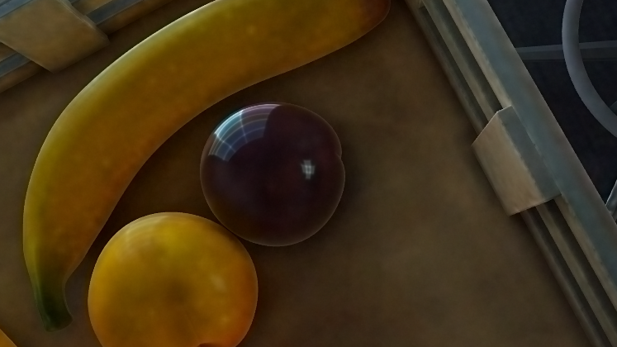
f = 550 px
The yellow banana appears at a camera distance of 20.0 cm.
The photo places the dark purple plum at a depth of 17.9 cm.
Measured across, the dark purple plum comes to 5.2 cm.
